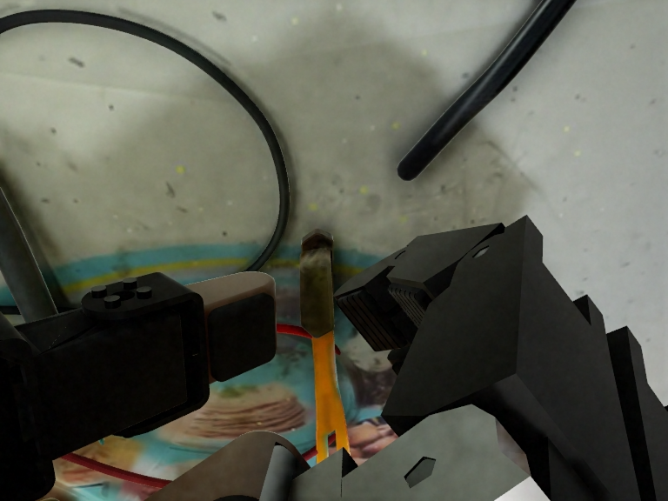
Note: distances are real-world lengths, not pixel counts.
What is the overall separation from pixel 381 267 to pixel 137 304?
0.225ft

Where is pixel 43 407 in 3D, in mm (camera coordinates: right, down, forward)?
(-65, 35, 124)

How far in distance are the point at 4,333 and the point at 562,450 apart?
110mm

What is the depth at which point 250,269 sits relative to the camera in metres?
0.20

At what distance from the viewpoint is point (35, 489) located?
0.420 ft

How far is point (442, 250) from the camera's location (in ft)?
0.41

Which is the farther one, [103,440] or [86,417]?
[103,440]

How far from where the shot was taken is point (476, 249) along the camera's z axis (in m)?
0.11

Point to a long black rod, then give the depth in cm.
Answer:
(531, 34), 16.0 cm

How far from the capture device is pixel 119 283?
0.15 m

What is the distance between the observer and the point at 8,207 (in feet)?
0.59

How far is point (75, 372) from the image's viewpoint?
127 millimetres

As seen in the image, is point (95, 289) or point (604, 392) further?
point (95, 289)

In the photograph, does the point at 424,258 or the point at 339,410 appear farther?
the point at 339,410

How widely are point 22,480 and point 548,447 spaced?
125 mm

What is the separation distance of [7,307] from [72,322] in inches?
3.58

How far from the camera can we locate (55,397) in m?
0.13

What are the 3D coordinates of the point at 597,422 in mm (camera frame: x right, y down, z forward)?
(33, 22, 70)
